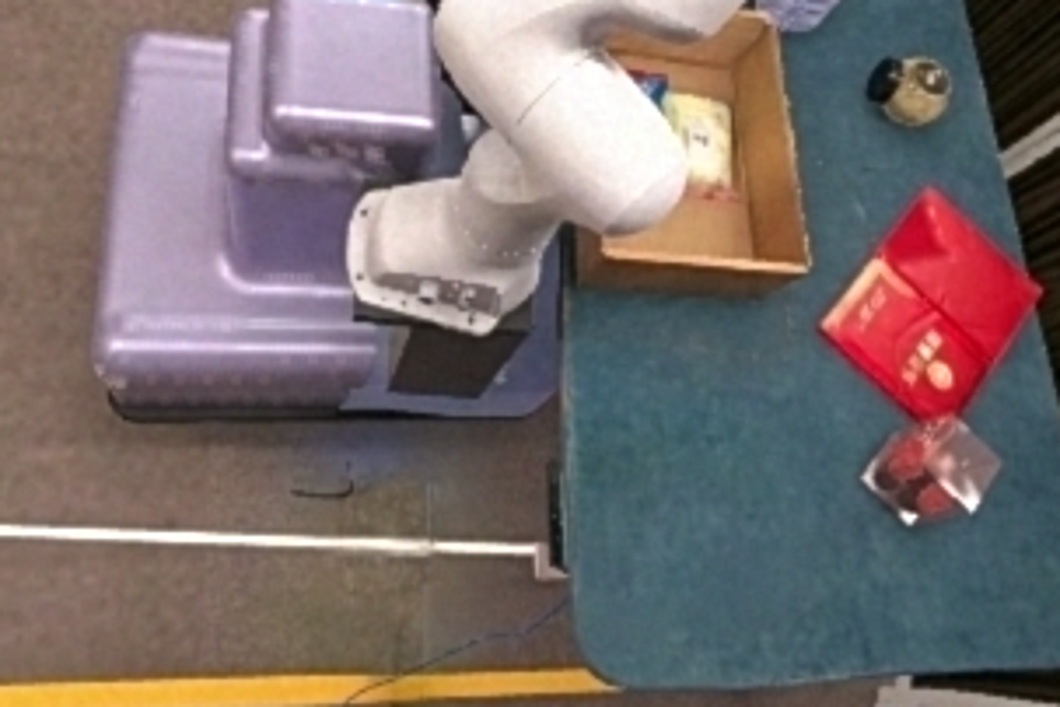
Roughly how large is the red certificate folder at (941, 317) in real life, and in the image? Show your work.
Real size ≈ 22.3 cm
Edge pixels: (868, 260), (996, 361)
Apparent size = √((996 − 868)² + (361 − 260)²) = 163 px
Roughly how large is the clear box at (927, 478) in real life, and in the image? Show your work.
Real size ≈ 13.2 cm
Edge pixels: (895, 511), (972, 434)
Apparent size = √((972 − 895)² + (511 − 434)²) = 109 px
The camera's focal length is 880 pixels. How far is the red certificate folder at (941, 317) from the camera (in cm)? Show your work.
Distance from the camera = focal length × real size / apparent size = 880 × 22.3 / 163 = 120.4 cm
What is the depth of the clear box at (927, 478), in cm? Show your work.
Distance from the camera = focal length × real size / apparent size = 880 × 13.2 / 109 = 106.6 cm
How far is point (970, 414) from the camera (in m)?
1.170
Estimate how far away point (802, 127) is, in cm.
125.6
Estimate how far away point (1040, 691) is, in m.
1.429
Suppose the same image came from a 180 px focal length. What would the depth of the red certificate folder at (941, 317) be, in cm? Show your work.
Distance from the camera = focal length × real size / apparent size = 180 × 22.3 / 163 = 24.6 cm
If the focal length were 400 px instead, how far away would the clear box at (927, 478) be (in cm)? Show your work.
Distance from the camera = focal length × real size / apparent size = 400 × 13.2 / 109 = 48.4 cm
